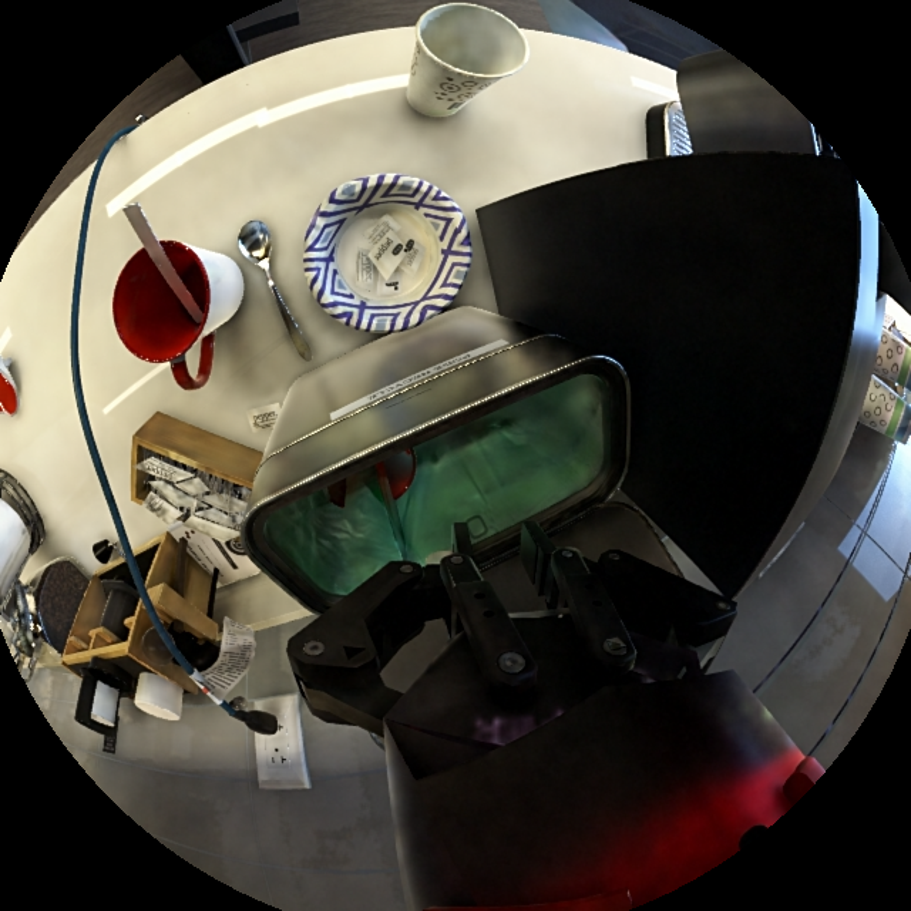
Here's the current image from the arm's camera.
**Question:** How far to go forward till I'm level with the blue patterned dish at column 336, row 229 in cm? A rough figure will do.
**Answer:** Around 13 centimetres forward.

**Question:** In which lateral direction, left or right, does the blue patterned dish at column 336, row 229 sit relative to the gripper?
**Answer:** My answer: left.

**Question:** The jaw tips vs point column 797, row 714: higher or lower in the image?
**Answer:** The jaw tips are higher in the image.

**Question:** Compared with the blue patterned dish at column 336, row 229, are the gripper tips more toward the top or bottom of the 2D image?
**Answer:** The gripper tips are closer to the bottom edge than the blue patterned dish at column 336, row 229.

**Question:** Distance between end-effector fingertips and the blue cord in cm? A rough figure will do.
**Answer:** 32 centimetres from the fingertips.

